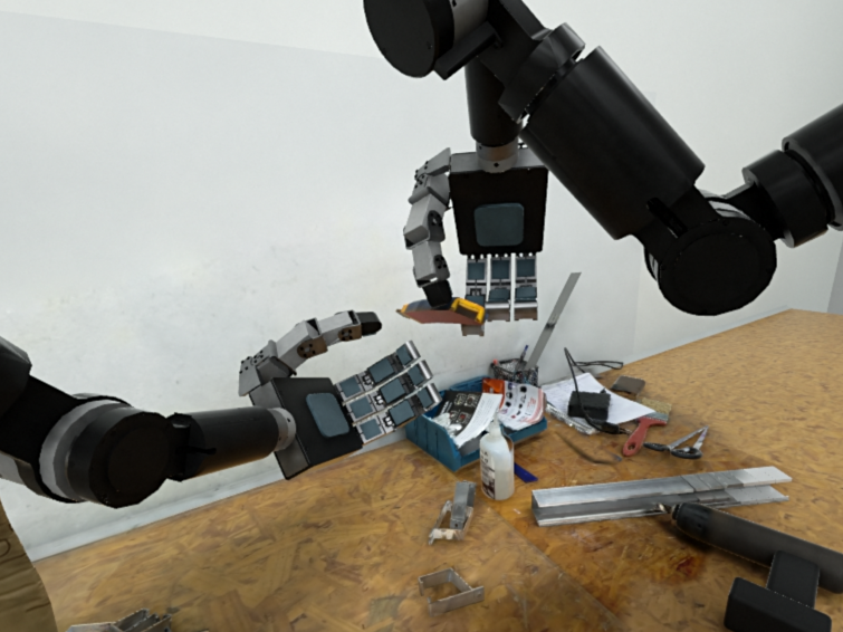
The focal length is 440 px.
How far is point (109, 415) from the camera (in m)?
0.274
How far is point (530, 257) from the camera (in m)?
0.546
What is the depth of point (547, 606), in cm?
47.6
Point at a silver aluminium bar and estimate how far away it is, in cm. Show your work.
Pixel: (641, 492)
Endpoints: (531, 509), (677, 494)
Apparent span = sqrt((677 - 531)^2 + (509 - 494)^2) = 147 px
Physical span ≈ 21.7 cm
Depth = focal length * physical span / apparent span = 440 * 21.7 / 147 = 65.0 cm
